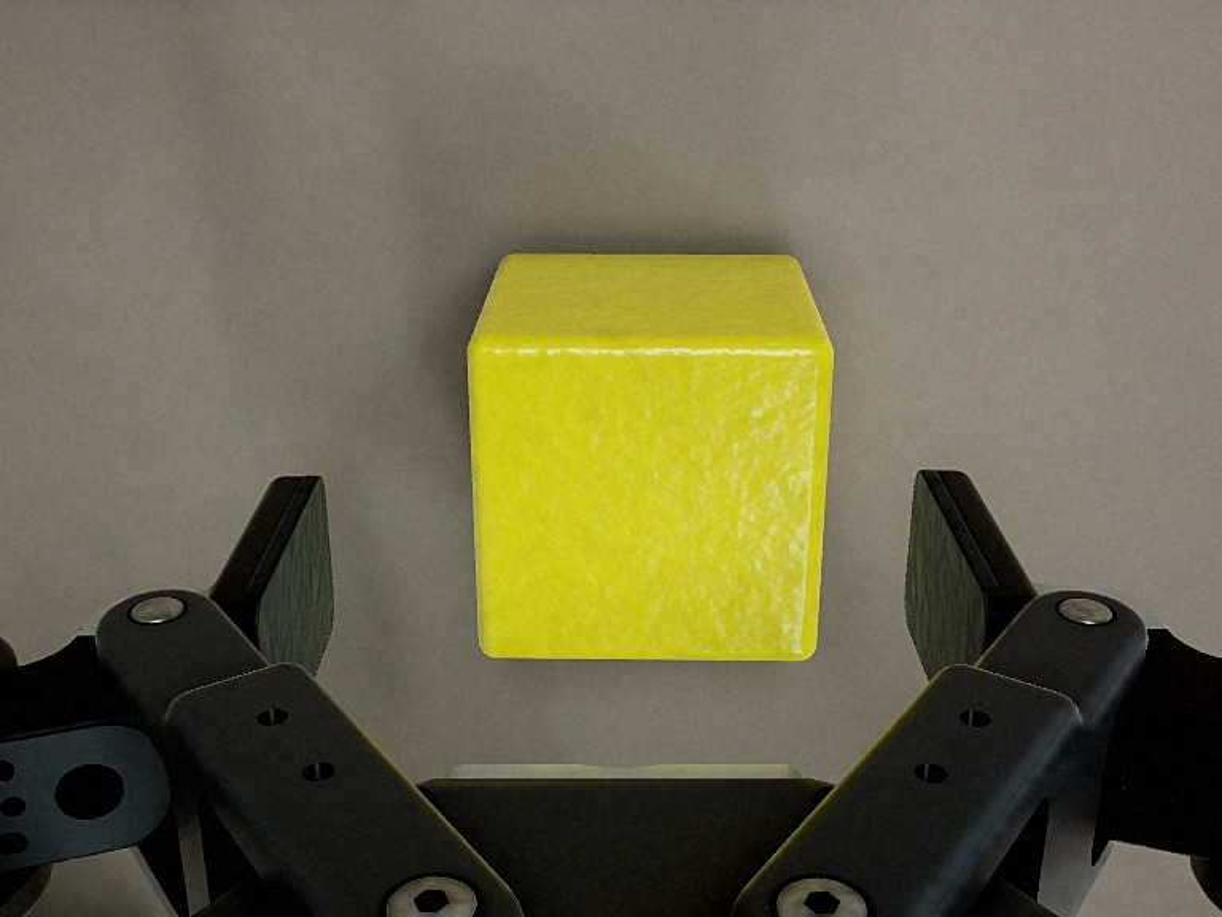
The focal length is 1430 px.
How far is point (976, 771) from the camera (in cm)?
10.7
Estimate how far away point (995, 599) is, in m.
0.15
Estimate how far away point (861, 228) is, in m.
0.23
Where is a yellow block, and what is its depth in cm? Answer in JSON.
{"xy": [681, 378], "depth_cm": 19.0}
